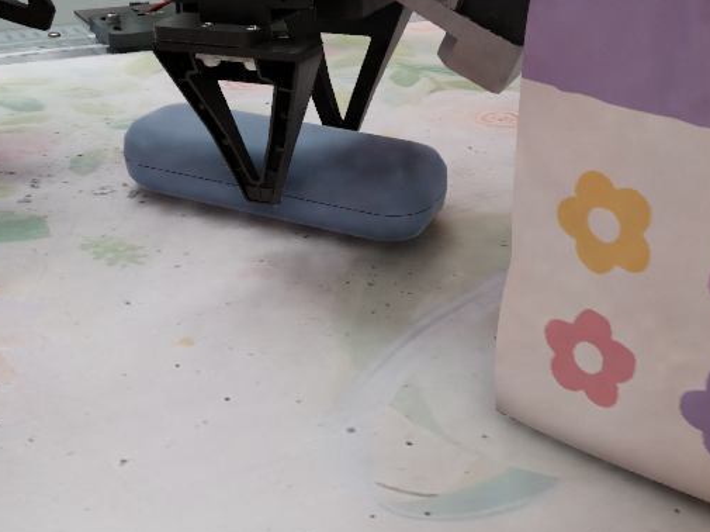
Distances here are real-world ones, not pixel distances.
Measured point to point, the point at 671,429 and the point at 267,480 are 118mm apart.
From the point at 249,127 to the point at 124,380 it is 167mm.
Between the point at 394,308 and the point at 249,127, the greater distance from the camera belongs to the point at 249,127.
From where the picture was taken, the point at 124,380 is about 318mm away.
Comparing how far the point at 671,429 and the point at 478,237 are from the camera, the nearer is the point at 671,429.
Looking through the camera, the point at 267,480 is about 275mm away.
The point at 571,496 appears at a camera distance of 274mm.
